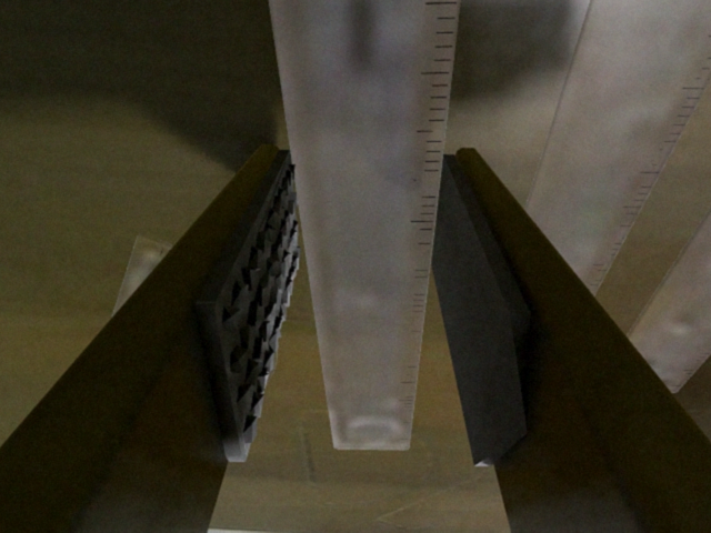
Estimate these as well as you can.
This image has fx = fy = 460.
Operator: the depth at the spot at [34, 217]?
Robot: 12.7 centimeters
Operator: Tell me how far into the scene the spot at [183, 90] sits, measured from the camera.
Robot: 10.1 centimeters
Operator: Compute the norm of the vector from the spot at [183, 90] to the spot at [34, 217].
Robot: 6.3 centimeters
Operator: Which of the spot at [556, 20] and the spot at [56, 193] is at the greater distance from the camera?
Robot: the spot at [56, 193]
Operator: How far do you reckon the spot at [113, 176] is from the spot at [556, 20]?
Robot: 10.7 centimeters
